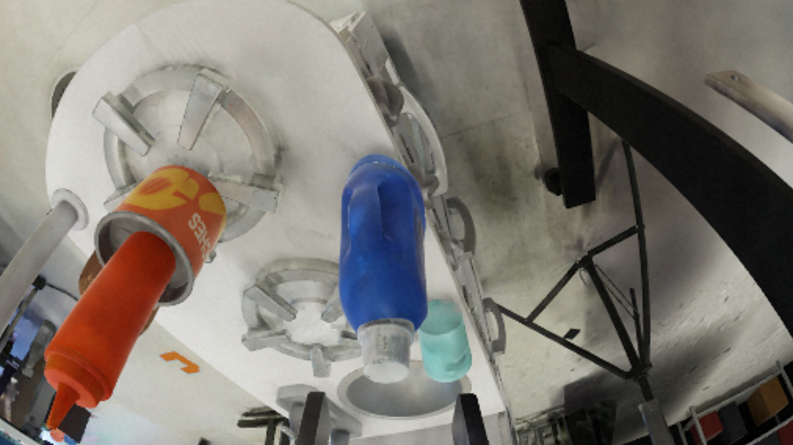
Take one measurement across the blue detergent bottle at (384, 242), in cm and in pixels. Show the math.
Physical size ≈ 4.4 cm
Edges: (340, 244), (424, 242)
Size in the image = √((424 − 340)² + (244 − 242)²) = 84 px
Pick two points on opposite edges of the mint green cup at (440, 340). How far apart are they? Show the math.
Physical size ≈ 3.9 cm
Edges: (420, 344), (466, 336)
Size in the image = √((466 − 420)² + (344 − 336)²) = 47 px
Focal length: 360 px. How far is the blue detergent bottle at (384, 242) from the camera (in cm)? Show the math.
Distance = focal length × physical size / size in the image = 360 × 4.4 / 84 = 18.9 cm
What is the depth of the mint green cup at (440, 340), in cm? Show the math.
Distance = focal length × physical size / size in the image = 360 × 3.9 / 47 = 29.9 cm
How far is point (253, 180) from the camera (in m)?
0.20
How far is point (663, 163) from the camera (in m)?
0.27
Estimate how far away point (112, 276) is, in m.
0.13
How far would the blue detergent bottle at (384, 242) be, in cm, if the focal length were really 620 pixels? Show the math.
Distance = focal length × physical size / size in the image = 620 × 4.4 / 84 = 32.5 cm
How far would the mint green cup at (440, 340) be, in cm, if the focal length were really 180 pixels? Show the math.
Distance = focal length × physical size / size in the image = 180 × 3.9 / 47 = 14.9 cm
